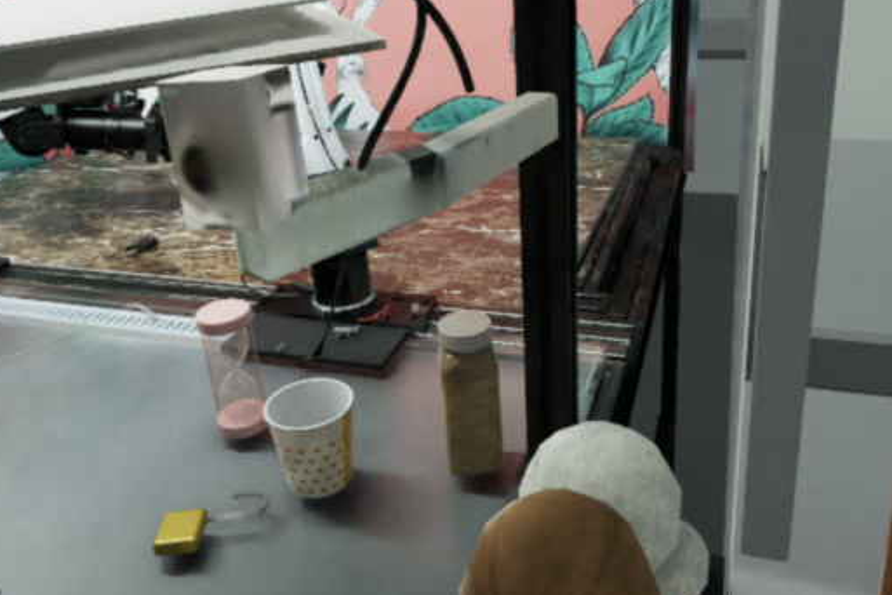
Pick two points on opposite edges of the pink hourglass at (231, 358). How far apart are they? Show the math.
Real size ≈ 11.8 cm
Endpoints: (220, 301), (248, 436)
Apparent size = √((248 − 220)² + (436 − 301)²) = 138 px
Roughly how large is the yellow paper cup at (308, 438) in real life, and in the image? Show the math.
Real size ≈ 8.8 cm
Endpoints: (308, 379), (308, 497)
Apparent size = 497 − 379 = 118 px
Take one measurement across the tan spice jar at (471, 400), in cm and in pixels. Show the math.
Real size ≈ 12.6 cm
Endpoints: (463, 311), (478, 473)
Apparent size = √((478 − 463)² + (473 − 311)²) = 163 px
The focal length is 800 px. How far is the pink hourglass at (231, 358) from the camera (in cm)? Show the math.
Distance = focal length × real size / apparent size = 800 × 11.8 / 138 = 68.4 cm
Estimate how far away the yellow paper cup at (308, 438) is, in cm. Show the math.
Distance = focal length × real size / apparent size = 800 × 8.8 / 118 = 59.7 cm
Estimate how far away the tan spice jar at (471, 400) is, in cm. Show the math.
Distance = focal length × real size / apparent size = 800 × 12.6 / 163 = 61.8 cm
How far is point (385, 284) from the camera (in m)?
0.948
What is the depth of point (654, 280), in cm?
108.1
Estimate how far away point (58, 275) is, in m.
1.029
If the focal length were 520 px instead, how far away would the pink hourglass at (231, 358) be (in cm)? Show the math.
Distance = focal length × real size / apparent size = 520 × 11.8 / 138 = 44.5 cm
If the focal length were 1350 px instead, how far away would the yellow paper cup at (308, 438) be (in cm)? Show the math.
Distance = focal length × real size / apparent size = 1350 × 8.8 / 118 = 100.7 cm
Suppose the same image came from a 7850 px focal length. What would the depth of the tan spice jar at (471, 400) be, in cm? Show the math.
Distance = focal length × real size / apparent size = 7850 × 12.6 / 163 = 606.8 cm
